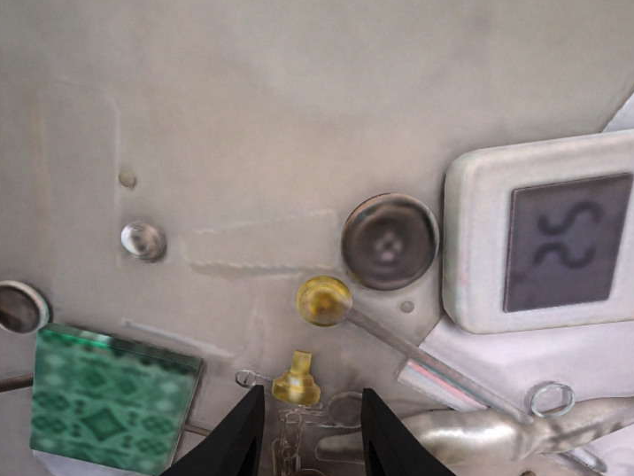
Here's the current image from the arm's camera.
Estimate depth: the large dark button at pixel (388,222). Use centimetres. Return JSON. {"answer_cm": 9.6}
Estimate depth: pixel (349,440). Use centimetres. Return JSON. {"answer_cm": 11.9}
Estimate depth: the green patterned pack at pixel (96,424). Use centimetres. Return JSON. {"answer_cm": 11.1}
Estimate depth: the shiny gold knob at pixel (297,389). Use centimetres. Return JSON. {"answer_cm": 9.9}
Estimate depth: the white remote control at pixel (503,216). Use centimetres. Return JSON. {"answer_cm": 8.2}
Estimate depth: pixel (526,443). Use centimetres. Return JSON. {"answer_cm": 10.8}
